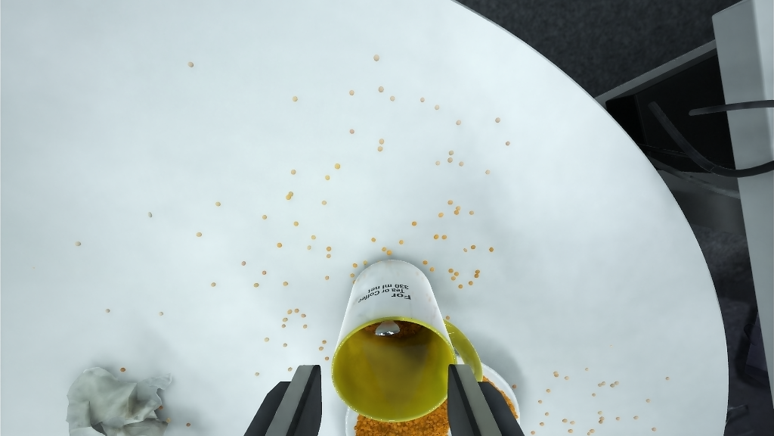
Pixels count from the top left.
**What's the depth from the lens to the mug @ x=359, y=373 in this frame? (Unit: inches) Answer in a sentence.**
The mug appears at a camera distance of 7.9 inches.

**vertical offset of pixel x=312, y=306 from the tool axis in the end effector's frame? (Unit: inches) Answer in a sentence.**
For the arm to point straight at pixel x=312, y=306, its up/down shift in the gripper frame is 2.6 inches down.

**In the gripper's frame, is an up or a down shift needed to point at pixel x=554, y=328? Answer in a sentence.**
To aim directly at pixel x=554, y=328, the end effector must shift, in its own frame, down.

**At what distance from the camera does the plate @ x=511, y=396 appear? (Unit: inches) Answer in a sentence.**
The camera is separated from the plate @ x=511, y=396 by 10.6 inches.

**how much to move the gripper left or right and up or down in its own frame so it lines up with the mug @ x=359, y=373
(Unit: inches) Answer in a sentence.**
Aligning the claw with the mug @ x=359, y=373 in the gripper's frame takes 0.8 inches left and 3.3 inches down.

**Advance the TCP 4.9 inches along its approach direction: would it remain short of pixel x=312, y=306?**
yes

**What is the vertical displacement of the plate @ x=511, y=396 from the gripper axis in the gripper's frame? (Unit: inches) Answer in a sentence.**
In the wrist view, the vertical jog that puts the tool tip in line with the plate @ x=511, y=396 is 6.3 inches down.

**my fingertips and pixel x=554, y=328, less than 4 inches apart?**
no

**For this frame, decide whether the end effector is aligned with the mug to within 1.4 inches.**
no

